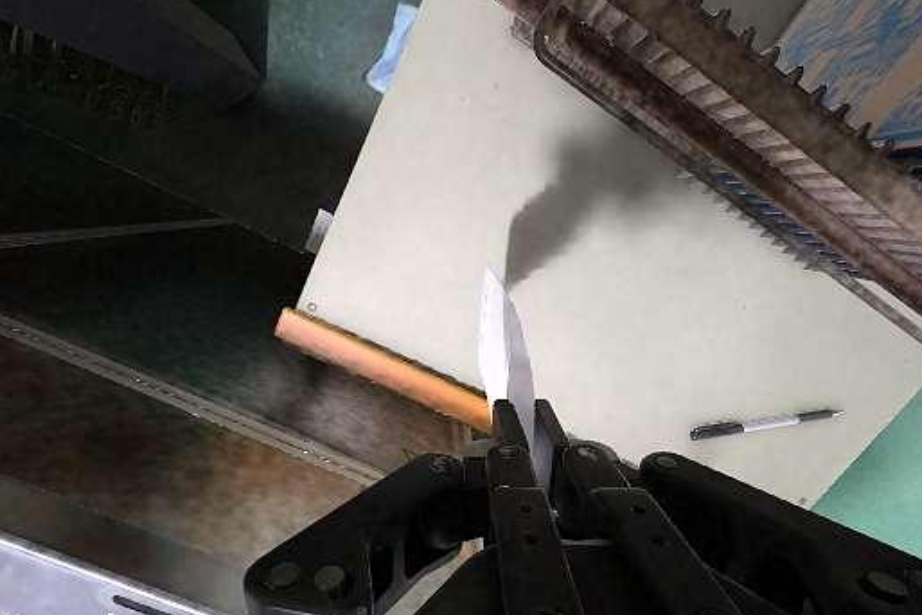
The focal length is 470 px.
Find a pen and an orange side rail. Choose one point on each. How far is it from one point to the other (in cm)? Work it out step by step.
Pen: pixel (719, 432), depth ≈ 50.3 cm
Orange side rail: pixel (405, 382), depth ≈ 48.7 cm
Difference in the image plane ≈ 33.8 cm
Depth difference = 50.3 - 48.7 = 1.6 cm
Distance = sqrt(difference in the image plane^2 + depth difference^2) = sqrt(33.8^2 + 1.6^2) = 33.8 cm
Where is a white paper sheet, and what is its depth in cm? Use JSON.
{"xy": [505, 337], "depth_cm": 21.3}
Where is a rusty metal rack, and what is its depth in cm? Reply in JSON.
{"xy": [687, 51], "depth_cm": 20.8}
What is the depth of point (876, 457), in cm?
140.2
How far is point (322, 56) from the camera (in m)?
1.109
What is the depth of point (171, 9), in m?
0.782
